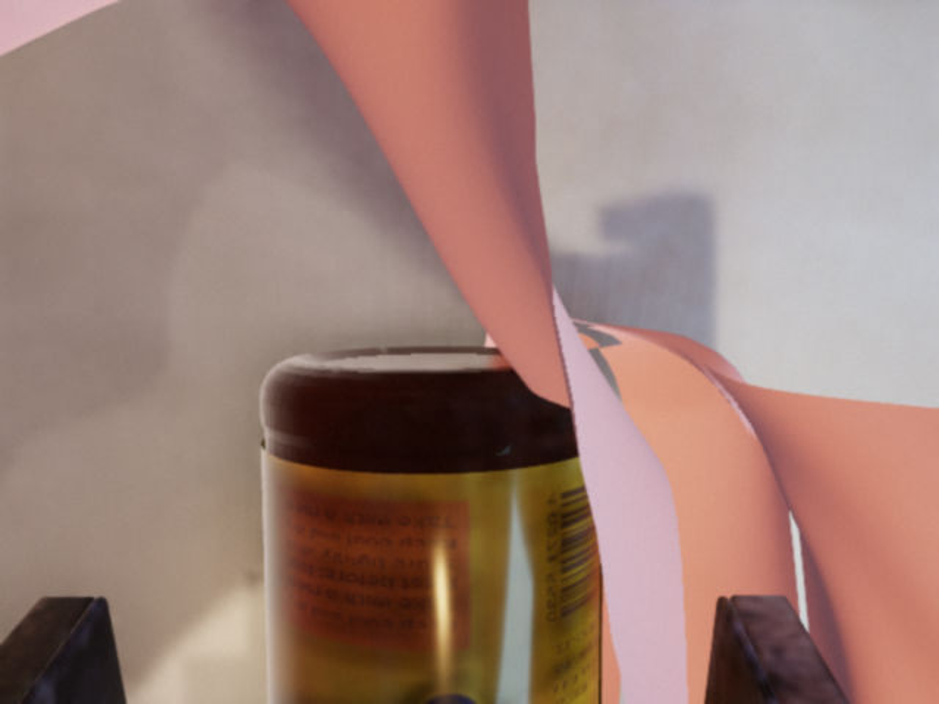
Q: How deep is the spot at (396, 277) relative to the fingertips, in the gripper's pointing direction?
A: 5.5 cm or so.
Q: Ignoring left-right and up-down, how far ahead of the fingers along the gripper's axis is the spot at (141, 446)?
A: Something like 3.9 cm.
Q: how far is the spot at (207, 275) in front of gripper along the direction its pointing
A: 4.9 cm.
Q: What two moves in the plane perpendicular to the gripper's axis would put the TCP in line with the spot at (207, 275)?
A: The sideways and vertical offset from the gripper's axis to the spot at (207, 275) is 3.7 cm to the left and 3.2 cm up.
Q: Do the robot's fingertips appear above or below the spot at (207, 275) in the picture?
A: The robot's fingertips appear below the spot at (207, 275) in the picture.
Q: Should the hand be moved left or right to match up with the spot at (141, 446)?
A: Left, judging by the image.
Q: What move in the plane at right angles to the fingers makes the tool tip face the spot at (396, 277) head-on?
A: Shift it 0.6 cm to the left and 3.0 cm up.
